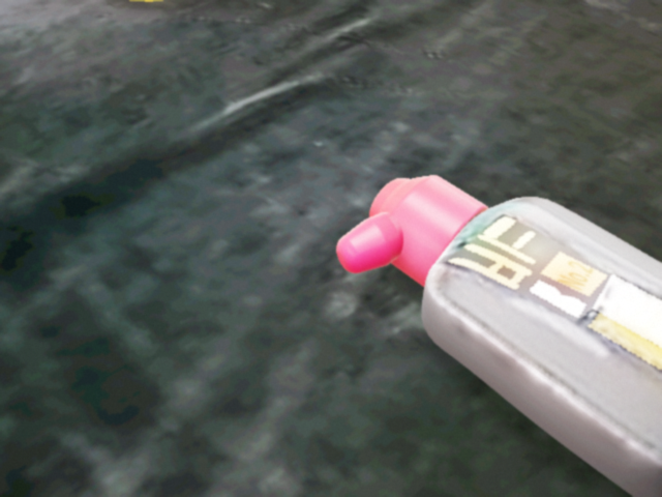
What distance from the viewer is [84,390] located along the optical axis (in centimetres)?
17.6

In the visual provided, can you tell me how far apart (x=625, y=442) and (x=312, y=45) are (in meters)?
0.20

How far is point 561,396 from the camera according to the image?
0.14 m

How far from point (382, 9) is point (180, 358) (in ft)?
0.63

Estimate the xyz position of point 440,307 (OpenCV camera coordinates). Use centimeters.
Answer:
(2.7, 1.4, 16.1)

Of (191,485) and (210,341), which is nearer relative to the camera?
(191,485)

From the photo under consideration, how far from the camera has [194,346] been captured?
0.18 m

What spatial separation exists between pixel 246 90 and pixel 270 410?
0.14 metres

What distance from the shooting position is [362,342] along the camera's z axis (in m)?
0.18

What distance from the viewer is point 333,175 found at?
0.23m

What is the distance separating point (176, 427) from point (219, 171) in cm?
9.6

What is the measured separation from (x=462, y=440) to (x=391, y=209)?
0.06m

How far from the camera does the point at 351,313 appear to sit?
0.625 ft

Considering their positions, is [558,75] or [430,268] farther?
[558,75]

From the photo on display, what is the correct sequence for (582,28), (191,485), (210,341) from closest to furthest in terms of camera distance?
(191,485)
(210,341)
(582,28)

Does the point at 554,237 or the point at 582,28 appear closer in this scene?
the point at 554,237

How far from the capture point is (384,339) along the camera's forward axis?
18.5cm

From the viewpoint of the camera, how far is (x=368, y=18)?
29.4cm

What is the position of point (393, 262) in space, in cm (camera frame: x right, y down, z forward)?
(1.8, 0.4, 18.6)

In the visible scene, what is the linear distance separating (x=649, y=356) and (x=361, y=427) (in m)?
0.07

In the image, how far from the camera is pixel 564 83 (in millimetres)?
259

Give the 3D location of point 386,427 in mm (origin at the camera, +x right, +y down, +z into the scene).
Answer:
(14, 46, 168)

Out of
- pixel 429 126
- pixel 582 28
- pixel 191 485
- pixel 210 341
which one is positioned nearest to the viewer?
pixel 191 485
